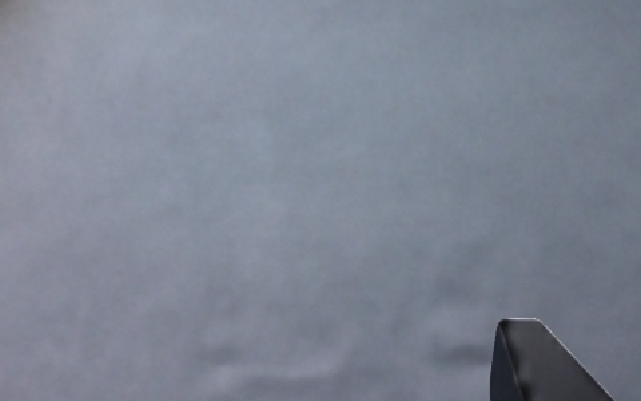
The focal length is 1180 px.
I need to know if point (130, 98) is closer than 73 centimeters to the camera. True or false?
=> True
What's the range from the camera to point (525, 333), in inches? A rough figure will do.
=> 5 inches, roughly.
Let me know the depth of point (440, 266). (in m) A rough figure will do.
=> About 0.34 meters from the camera.
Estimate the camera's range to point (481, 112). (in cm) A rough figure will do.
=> The camera is 35 centimeters from point (481, 112).
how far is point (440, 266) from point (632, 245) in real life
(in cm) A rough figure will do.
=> They're about 5 centimeters apart.
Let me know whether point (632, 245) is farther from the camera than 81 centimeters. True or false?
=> False
